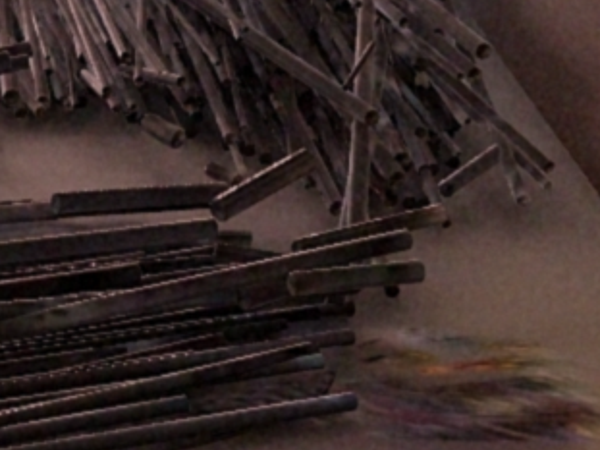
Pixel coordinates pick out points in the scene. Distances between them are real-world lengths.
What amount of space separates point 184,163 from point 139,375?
0.10 metres

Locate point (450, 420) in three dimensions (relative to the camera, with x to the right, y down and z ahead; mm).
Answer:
(26, 33, 384)

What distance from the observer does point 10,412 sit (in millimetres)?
360

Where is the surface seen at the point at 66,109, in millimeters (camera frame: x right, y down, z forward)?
(-49, -25, 486)

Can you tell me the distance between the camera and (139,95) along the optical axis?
50.4 cm

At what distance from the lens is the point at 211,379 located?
381 millimetres

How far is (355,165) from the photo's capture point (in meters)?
0.45

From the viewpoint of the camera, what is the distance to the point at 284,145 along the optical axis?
0.48 metres

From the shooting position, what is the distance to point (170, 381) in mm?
376

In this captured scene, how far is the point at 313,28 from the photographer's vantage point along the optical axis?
518mm

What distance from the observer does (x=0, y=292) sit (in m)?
0.39

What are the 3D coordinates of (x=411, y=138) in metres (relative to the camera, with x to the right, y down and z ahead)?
(0.024, -0.018, 0.479)

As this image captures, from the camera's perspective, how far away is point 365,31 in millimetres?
499

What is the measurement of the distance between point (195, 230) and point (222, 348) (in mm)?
35
